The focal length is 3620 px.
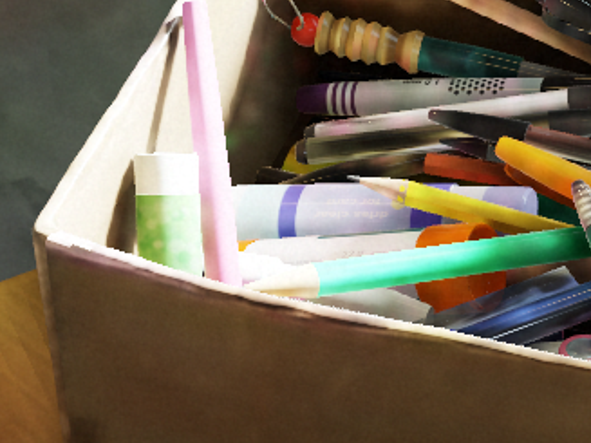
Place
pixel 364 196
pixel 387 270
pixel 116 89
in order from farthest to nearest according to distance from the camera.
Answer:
pixel 116 89, pixel 364 196, pixel 387 270

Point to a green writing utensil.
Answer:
(299, 284)

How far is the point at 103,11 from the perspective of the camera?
1.99 metres

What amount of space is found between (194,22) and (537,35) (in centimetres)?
12.7

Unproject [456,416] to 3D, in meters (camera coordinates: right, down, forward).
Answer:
(0.045, 0.054, 1.004)

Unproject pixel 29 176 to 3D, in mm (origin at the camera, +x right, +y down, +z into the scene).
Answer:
(-139, -24, 1900)

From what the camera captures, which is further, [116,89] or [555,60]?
[116,89]

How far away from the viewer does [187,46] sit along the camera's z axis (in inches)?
42.79

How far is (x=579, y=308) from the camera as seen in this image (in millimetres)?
1061

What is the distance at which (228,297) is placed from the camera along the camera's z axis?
1.00m

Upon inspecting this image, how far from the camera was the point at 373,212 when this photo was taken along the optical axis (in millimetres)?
1108

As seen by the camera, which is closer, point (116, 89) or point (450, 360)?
point (450, 360)

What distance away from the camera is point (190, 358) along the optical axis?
3.363ft

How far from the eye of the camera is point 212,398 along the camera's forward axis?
1.03 metres

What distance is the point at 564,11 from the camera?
3.743ft

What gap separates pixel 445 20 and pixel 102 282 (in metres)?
0.21

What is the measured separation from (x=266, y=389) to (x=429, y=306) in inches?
2.94

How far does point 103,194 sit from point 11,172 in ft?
2.77
